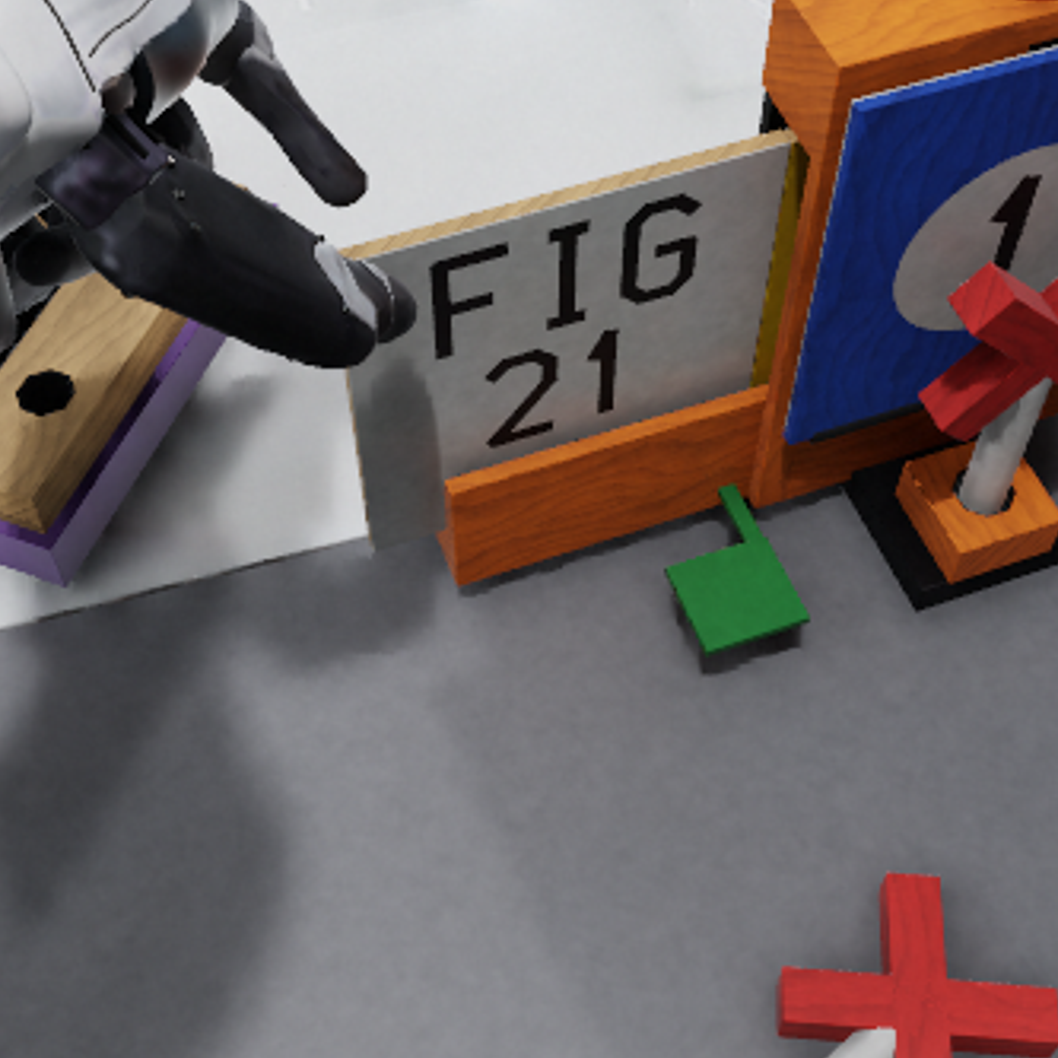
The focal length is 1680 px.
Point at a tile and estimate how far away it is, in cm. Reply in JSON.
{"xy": [662, 268], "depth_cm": 39.8}
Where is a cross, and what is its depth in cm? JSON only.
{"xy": [1056, 338], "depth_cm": 39.7}
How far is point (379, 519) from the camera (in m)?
0.437
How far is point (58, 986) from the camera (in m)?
0.406
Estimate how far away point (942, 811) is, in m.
0.432
